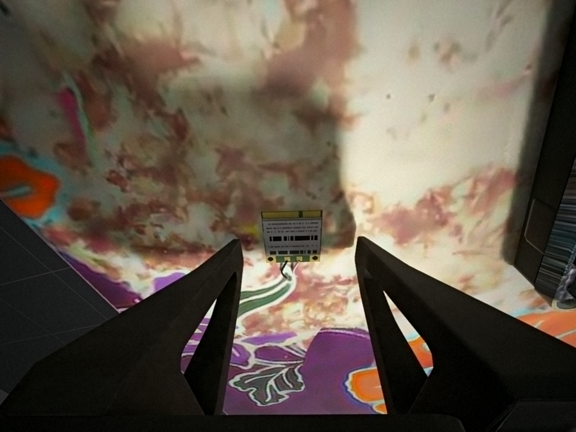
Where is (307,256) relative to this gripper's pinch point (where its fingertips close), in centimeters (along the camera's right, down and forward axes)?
(0.5, 0.5, 0.8)

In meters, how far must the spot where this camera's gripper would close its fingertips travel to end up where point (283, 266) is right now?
0.017

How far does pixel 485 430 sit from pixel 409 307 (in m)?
0.027

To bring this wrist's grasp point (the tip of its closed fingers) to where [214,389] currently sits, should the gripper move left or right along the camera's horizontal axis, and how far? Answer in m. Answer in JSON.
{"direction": "left", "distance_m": 0.029}

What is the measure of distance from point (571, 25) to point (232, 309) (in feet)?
0.465

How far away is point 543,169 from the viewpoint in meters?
0.097

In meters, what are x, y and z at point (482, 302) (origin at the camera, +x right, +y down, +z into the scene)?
(0.044, 0.020, 0.058)

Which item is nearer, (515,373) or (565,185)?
(515,373)

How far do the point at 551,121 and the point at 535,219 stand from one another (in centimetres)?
4.1

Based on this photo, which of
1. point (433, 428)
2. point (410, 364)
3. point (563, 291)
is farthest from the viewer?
point (563, 291)

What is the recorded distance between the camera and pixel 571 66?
78mm

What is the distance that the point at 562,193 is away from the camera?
3.63 inches

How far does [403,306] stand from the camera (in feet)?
0.228

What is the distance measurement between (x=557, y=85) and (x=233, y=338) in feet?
0.472

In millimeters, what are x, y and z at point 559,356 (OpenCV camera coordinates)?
(45, 23, 42)

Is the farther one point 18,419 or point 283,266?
point 283,266

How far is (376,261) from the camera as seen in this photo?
88mm

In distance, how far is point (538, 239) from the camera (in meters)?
0.108

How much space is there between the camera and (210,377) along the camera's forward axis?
0.280 feet

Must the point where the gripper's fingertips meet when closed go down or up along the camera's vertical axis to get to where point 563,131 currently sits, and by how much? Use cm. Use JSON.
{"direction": "up", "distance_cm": 4.3}

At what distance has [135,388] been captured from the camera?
0.043m

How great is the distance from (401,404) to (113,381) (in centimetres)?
8.1

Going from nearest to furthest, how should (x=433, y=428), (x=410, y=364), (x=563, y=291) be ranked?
(x=433, y=428) < (x=410, y=364) < (x=563, y=291)

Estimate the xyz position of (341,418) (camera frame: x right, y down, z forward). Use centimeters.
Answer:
(0.7, 2.8, 3.5)

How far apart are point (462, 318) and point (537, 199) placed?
0.287 ft

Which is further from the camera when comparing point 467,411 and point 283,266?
point 283,266

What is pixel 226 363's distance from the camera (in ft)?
0.301
